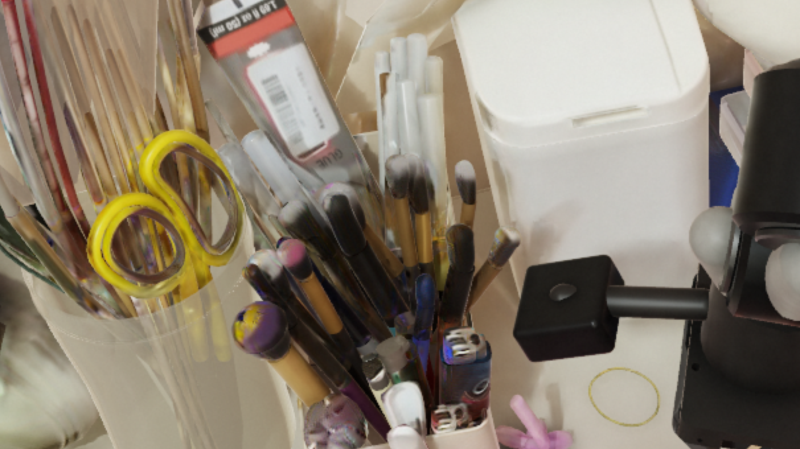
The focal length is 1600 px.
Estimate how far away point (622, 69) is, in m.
0.813
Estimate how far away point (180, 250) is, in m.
0.732
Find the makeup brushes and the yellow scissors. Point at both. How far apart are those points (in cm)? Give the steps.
Makeup brushes: at (384, 276), depth ≈ 79.5 cm
Yellow scissors: at (163, 206), depth ≈ 72.9 cm
Difference in the image plane ≈ 10.0 cm
Depth difference = 79.5 − 72.9 = 6.6 cm
Distance = √(difference in the image plane² + depth difference²) = √(10.0² + 6.6²) = 12.0 cm
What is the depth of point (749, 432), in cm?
67.3
